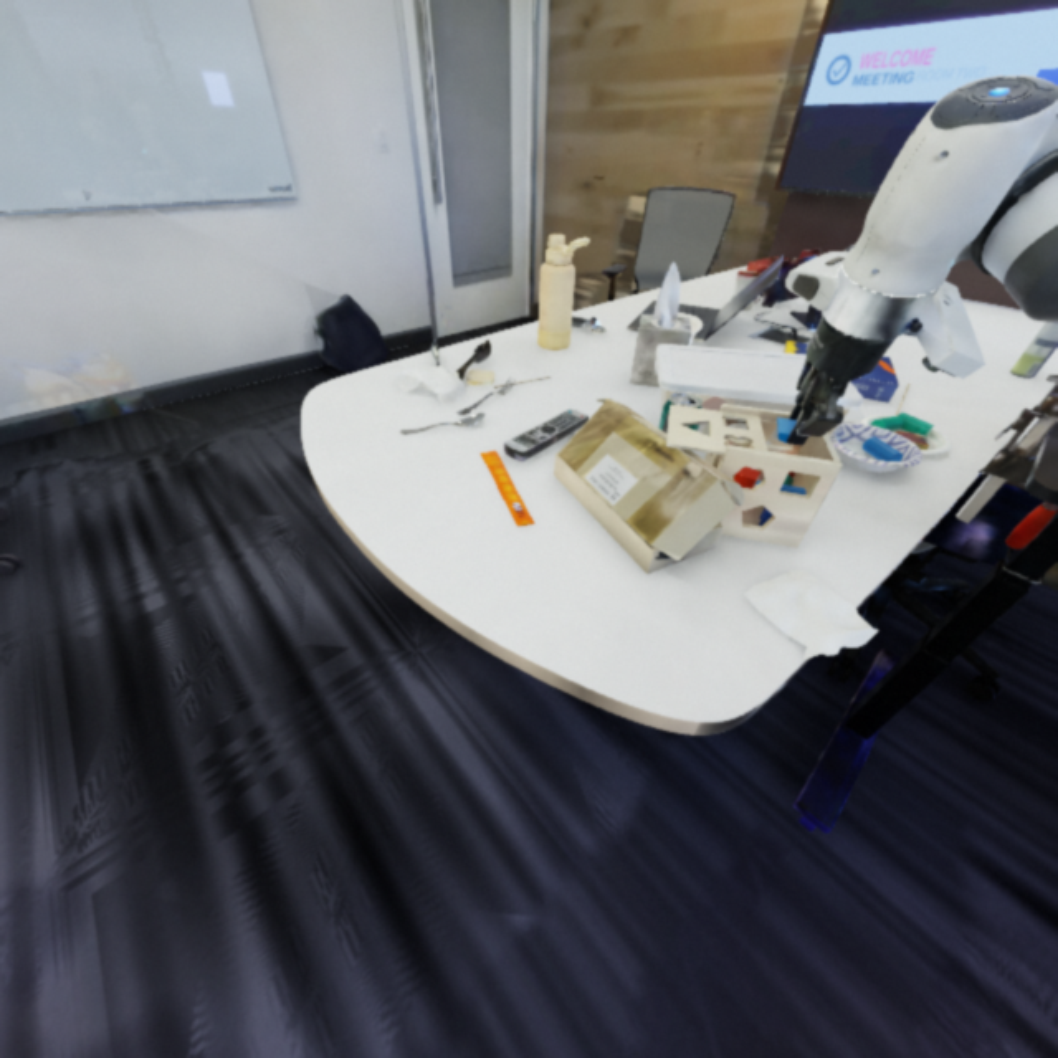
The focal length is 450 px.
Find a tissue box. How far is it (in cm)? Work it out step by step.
Position in the image: (645, 351)
Edges: (640, 321), (690, 330)
Size in the image = sqrt((690 - 640)**2 + (330 - 321)**2) = 51 px
Actual size ~ 11.5 cm
Distance = focal length * actual size / size in the image = 450 * 11.5 / 51 = 101.5 cm
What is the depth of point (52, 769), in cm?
110.3
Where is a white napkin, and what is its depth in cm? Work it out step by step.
Position in the image: (822, 622)
Edges: (777, 577), (842, 646)
Size in the image = sqrt((842 - 777)**2 + (646 - 577)**2) = 95 px
Actual size ~ 11.1 cm
Distance = focal length * actual size / size in the image = 450 * 11.1 / 95 = 52.6 cm
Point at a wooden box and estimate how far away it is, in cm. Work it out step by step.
Position in the image: (789, 514)
Edges: (738, 537), (761, 408)
Size in the image = sqrt((761 - 738)**2 + (537 - 408)**2) = 131 px
Actual size ~ 19.5 cm
Distance = focal length * actual size / size in the image = 450 * 19.5 / 131 = 67.0 cm
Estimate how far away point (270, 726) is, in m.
1.194
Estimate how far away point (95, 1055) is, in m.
0.766
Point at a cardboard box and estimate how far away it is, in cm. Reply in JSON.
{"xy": [658, 480], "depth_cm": 61.2}
